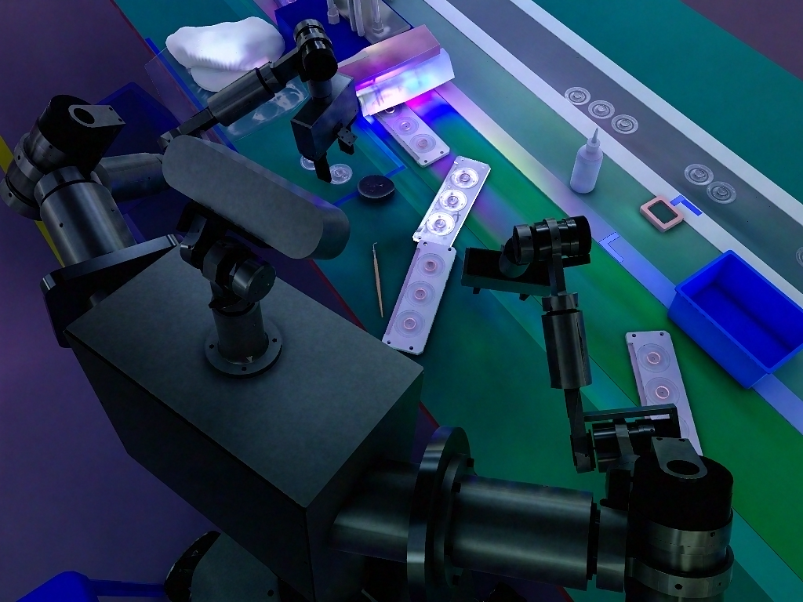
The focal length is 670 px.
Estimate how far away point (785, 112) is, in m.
1.407
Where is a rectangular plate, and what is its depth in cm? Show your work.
Position in the image: (423, 279)
Edges: (400, 290), (439, 303)
Size in the image = sqrt((439 - 400)**2 + (303 - 290)**2) = 41 px
Actual size ~ 7.5 cm
Distance = focal length * actual size / size in the image = 670 * 7.5 / 41 = 122.6 cm
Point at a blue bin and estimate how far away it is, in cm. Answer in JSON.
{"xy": [723, 295], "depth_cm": 118.8}
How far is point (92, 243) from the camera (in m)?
0.745
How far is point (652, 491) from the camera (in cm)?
52.2
